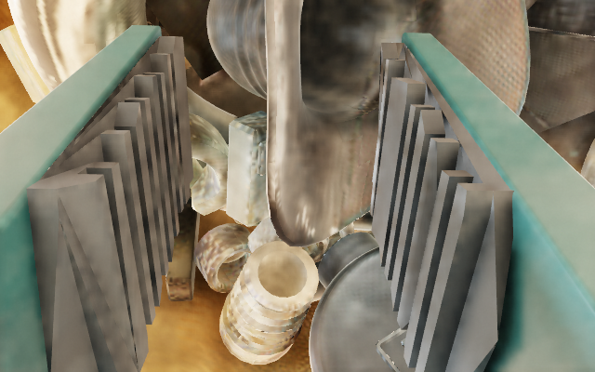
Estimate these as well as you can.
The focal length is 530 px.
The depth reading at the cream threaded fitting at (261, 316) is 12.7 centimeters.
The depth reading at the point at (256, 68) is 11.7 centimeters.
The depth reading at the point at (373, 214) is 7.5 centimeters.
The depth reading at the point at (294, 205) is 10.1 centimeters.
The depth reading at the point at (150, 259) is 5.7 centimeters.
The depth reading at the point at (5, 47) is 14.5 centimeters.
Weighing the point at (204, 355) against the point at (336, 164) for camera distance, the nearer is the point at (336, 164).
